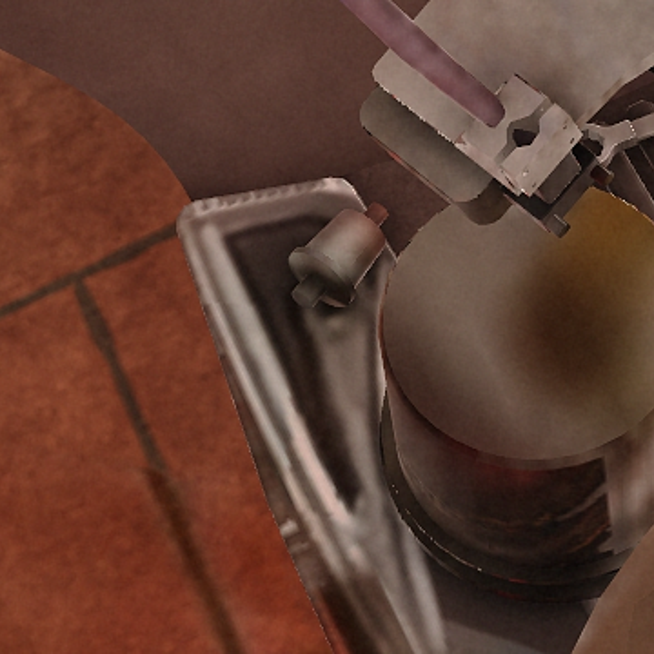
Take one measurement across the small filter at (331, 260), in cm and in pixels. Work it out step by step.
True span ≈ 4.3 cm
Edge pixels: (304, 306), (360, 212)
Span in the image = √((360 - 304)² + (306 - 212)²) = 109 px
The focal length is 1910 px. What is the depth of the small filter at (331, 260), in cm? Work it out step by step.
Distance = focal length × true span / span in the image = 1910 × 4.3 / 109 = 75.3 cm
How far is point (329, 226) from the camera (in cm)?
74.2
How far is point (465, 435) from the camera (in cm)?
59.9
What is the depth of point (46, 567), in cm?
110.1
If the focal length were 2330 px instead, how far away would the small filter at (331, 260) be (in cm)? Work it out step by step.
Distance = focal length × true span / span in the image = 2330 × 4.3 / 109 = 91.9 cm
